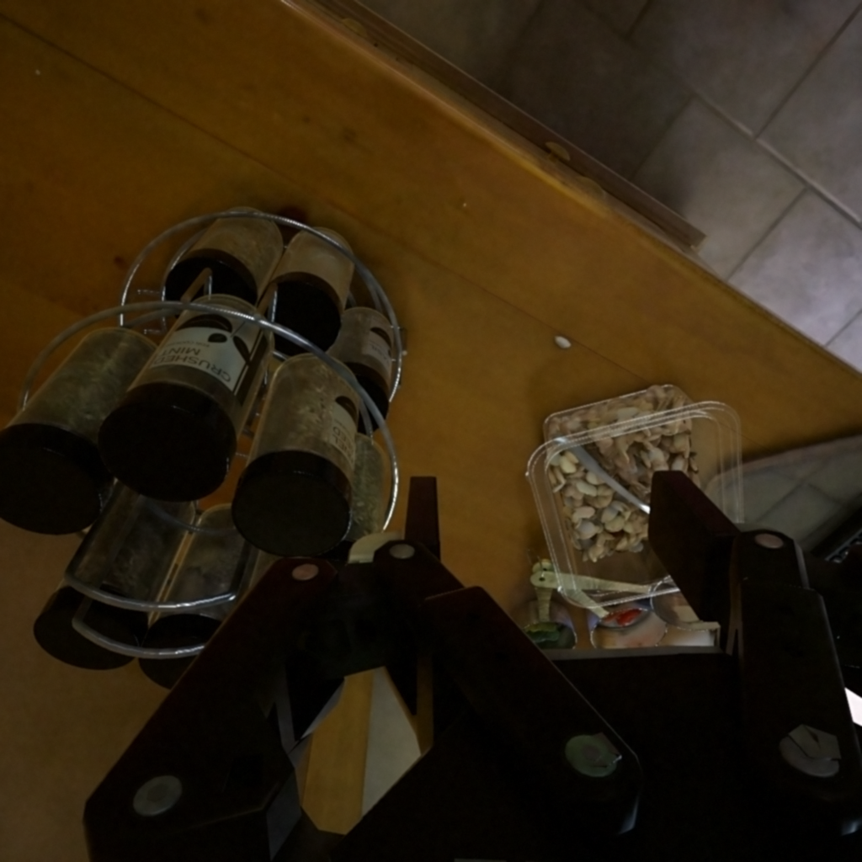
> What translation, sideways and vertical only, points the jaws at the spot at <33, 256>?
Left by 288 mm, up by 40 mm
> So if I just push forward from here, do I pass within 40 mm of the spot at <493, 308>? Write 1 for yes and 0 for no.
1
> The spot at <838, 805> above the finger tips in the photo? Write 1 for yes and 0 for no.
0
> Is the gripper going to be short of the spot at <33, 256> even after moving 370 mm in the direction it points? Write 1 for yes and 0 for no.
0
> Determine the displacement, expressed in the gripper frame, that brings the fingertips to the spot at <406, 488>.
Left by 46 mm, down by 153 mm, forward by 333 mm
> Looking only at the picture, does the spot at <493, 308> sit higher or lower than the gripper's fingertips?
Higher
